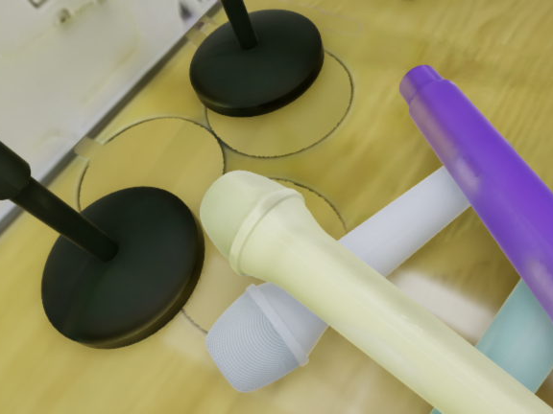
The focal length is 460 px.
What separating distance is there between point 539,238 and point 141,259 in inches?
8.92

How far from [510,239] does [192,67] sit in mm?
293

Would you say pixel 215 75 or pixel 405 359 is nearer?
pixel 405 359

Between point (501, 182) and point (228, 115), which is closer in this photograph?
point (501, 182)

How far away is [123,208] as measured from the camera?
32.5cm

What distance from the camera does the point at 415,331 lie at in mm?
187

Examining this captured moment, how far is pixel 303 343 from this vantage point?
0.753ft

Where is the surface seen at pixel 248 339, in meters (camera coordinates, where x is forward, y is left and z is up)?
(0.224, 0.014, -0.065)

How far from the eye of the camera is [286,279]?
21.3 centimetres

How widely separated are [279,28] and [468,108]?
19.3 cm

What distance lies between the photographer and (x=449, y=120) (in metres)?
0.244

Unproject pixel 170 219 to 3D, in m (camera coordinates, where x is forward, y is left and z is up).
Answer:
(0.312, 0.072, -0.009)

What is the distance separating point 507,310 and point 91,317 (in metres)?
0.239

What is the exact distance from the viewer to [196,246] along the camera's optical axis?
30.2cm

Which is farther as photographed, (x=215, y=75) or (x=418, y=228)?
(x=215, y=75)

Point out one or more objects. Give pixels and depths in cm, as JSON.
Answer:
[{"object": "black microphone stand", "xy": [119, 280], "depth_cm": 29.3}, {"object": "cream microphone", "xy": [280, 236], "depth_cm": 21.3}, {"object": "purple microphone", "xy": [527, 234], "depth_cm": 19.4}]

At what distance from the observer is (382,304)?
0.194 meters

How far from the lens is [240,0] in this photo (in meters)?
0.337
